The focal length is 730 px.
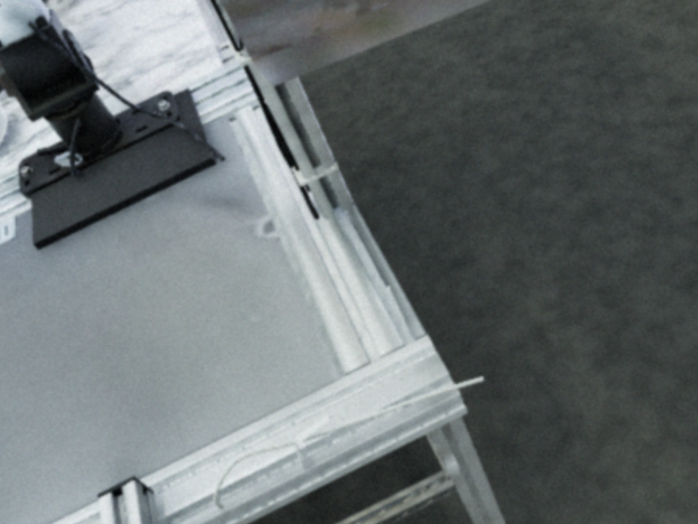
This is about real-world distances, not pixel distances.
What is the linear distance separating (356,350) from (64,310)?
311 millimetres

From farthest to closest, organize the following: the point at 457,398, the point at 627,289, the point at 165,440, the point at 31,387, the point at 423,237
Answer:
the point at 423,237
the point at 627,289
the point at 31,387
the point at 165,440
the point at 457,398

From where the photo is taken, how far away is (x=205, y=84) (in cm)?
89.5

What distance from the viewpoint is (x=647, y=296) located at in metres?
1.384

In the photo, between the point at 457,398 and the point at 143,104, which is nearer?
the point at 457,398

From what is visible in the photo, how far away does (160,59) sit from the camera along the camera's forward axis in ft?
3.132

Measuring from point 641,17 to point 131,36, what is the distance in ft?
4.653

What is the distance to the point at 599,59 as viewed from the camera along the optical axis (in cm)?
184.3

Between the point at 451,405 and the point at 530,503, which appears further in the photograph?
the point at 530,503

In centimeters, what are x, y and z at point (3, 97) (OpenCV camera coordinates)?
(-47.9, -22.9, 102.1)

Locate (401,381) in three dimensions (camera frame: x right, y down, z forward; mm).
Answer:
(39, 89, 545)

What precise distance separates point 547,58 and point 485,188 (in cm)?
47.6

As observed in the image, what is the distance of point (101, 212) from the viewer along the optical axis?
0.776 metres

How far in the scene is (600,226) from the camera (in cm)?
151.9

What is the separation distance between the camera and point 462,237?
1.615 metres

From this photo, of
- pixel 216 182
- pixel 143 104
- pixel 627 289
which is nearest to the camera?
pixel 216 182

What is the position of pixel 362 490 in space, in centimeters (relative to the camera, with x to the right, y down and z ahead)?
(2.5, 41.0, 131.7)

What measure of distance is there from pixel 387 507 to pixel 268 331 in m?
0.631

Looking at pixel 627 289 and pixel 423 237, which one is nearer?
pixel 627 289

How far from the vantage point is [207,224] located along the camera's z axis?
0.724 metres

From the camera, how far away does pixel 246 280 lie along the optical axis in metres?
0.659

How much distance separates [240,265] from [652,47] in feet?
5.000

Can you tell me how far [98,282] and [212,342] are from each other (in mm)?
166
